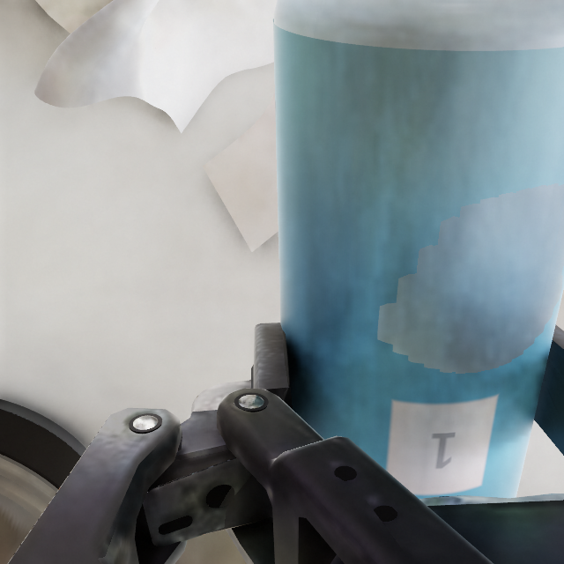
measured depth of the point at (278, 352) (centimeters): 13.9
the point at (207, 297) distance from viewpoint (centimeters): 31.6
the point at (325, 11) to the point at (207, 297) dist (centimeters): 22.2
Euclidean the point at (237, 301)–the point at (300, 328) (centimeters): 18.0
the point at (494, 397) camera range (centimeters): 13.1
